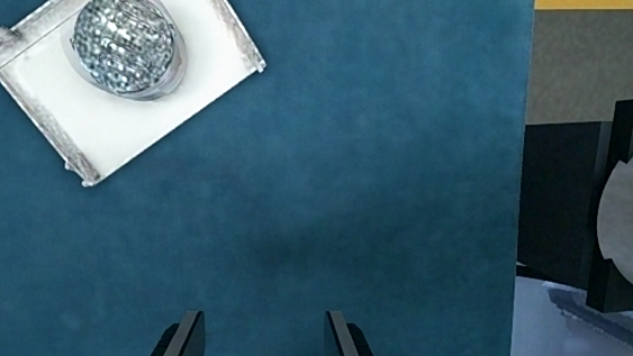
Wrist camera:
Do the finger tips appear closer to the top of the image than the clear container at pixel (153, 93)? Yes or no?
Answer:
no
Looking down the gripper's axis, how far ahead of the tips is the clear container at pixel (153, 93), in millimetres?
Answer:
59
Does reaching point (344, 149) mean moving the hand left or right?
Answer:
right
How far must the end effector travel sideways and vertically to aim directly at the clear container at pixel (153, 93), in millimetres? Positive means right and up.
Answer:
-65, +111
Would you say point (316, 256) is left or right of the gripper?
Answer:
right
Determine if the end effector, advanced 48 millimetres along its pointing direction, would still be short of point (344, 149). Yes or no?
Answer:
yes
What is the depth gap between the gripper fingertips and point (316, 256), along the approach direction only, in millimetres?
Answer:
95
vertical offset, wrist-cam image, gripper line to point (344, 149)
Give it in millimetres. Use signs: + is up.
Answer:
+77
